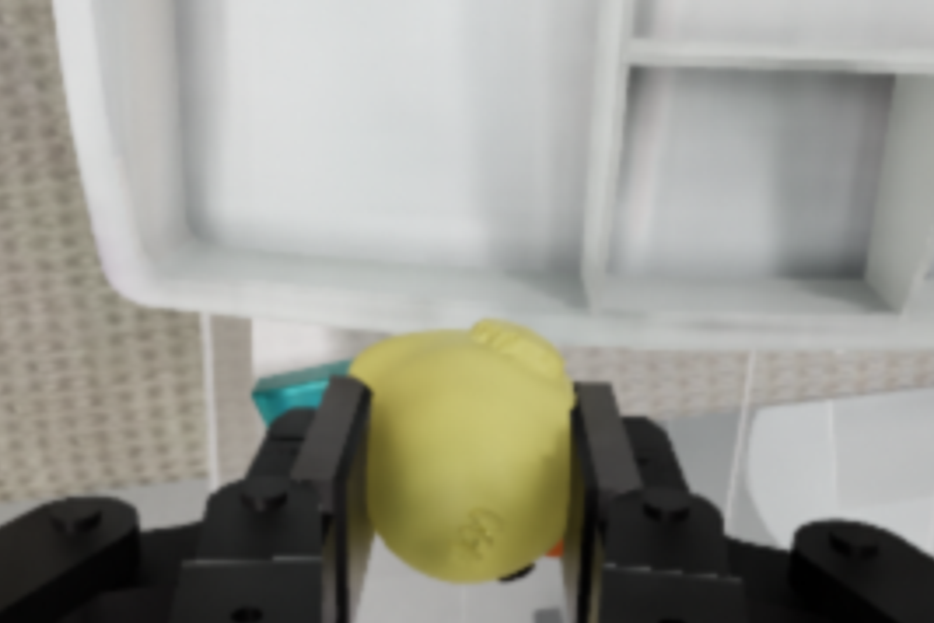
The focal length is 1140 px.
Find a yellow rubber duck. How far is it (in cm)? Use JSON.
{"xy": [463, 463], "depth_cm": 13.8}
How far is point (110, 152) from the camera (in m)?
0.194
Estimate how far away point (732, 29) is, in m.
0.219
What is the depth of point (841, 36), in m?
0.219
